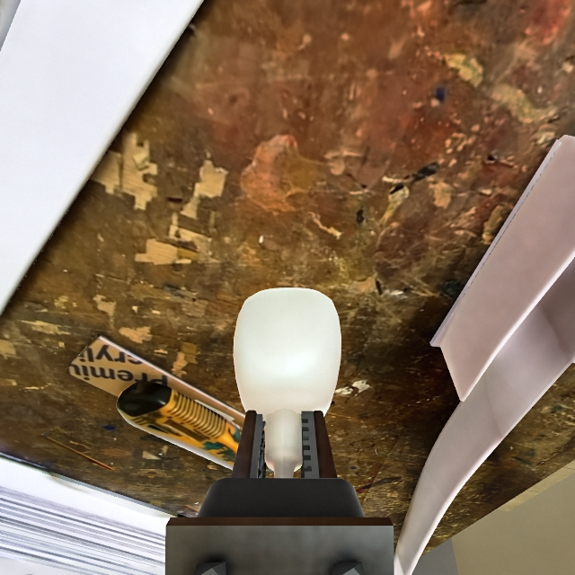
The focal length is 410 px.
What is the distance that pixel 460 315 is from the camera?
0.772ft

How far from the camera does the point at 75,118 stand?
0.17m

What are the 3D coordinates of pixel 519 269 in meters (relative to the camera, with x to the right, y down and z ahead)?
(0.109, -0.008, 0.189)

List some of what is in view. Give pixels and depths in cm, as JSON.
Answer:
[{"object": "brown cardboard strip", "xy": [94, 368], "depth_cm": 28.0}]

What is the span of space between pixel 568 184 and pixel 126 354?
0.26m

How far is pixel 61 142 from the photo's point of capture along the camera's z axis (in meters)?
0.17

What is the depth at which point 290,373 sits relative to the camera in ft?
0.47

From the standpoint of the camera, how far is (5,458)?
36.2 centimetres

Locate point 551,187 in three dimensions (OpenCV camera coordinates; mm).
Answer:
(115, -44, 177)

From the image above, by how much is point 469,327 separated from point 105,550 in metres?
0.49

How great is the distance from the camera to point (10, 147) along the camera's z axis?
175mm

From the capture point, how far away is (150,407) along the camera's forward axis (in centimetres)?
27.9

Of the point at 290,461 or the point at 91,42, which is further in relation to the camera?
the point at 91,42

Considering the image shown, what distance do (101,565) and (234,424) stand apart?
1.153 ft

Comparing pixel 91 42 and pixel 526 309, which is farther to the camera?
pixel 526 309

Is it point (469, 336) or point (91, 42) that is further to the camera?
point (469, 336)

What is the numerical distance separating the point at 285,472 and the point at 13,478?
38.7 centimetres

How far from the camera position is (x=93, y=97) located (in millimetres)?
163
